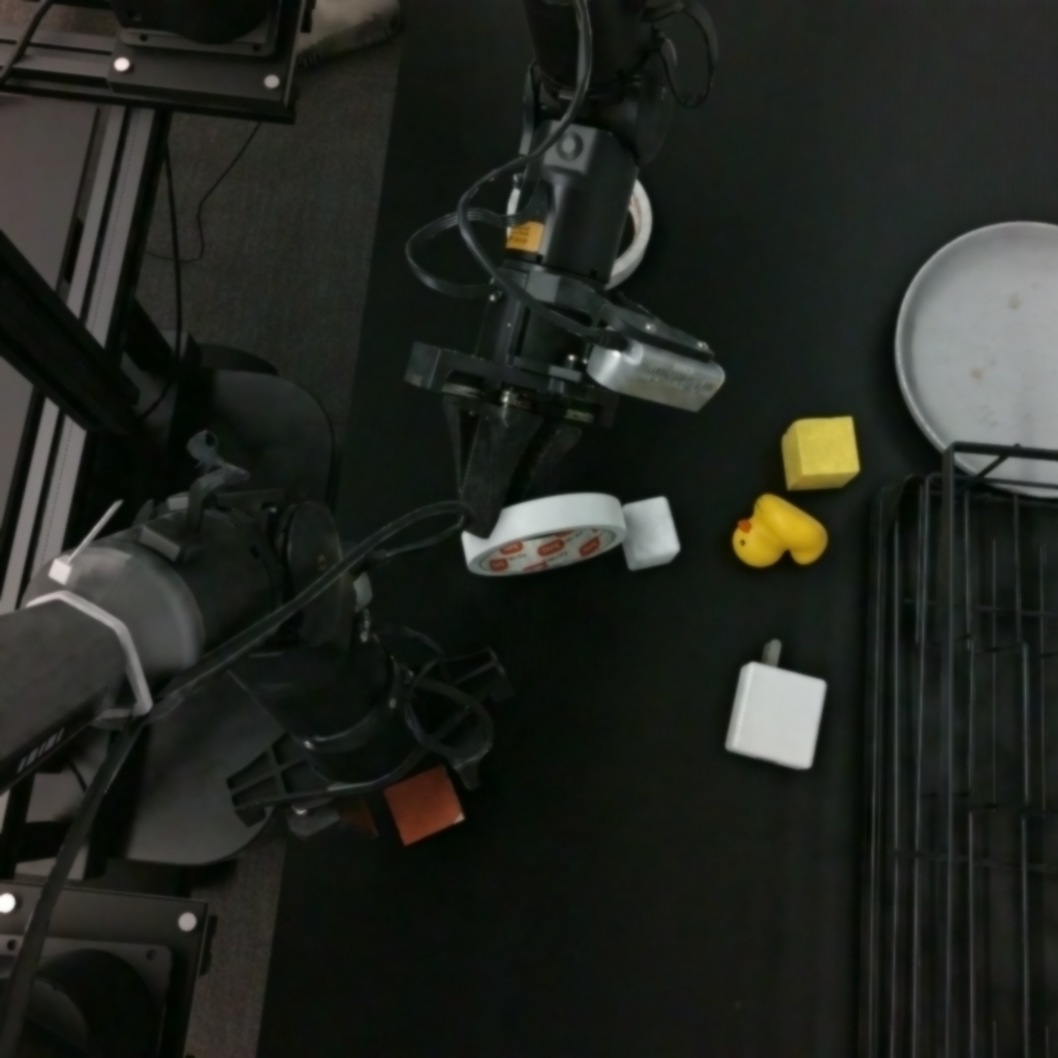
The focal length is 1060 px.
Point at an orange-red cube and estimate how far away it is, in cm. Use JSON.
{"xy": [426, 792], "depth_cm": 58.1}
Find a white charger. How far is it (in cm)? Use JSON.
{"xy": [770, 706], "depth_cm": 61.1}
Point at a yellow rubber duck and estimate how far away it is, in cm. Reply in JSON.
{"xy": [761, 550], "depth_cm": 62.9}
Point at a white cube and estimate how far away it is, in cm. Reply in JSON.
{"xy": [652, 535], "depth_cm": 62.1}
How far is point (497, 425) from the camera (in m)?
0.539
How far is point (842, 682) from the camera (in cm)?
64.0
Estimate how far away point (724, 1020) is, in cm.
59.2
